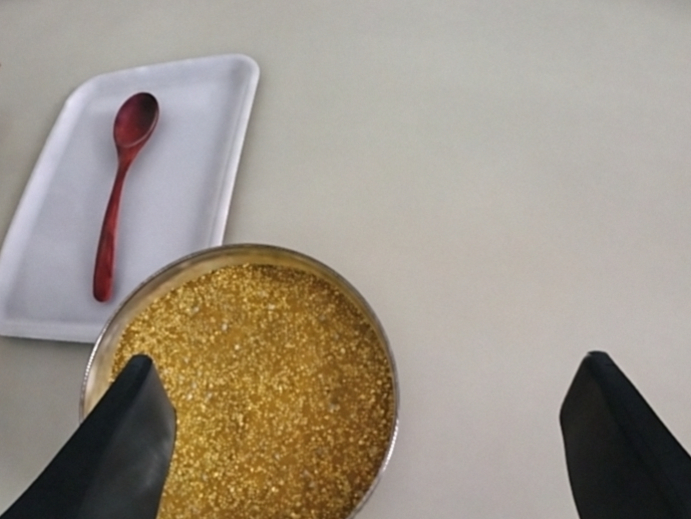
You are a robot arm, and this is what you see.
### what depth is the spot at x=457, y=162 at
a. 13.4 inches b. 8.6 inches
a.

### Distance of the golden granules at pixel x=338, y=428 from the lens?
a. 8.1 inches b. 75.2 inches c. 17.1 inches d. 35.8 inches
a.

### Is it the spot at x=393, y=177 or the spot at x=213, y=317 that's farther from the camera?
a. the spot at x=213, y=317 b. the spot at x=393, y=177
b.

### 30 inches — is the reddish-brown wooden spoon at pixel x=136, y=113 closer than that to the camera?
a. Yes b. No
a.

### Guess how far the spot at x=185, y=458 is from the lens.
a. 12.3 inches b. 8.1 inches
b.

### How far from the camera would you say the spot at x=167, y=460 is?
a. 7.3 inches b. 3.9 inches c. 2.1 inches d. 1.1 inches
b.

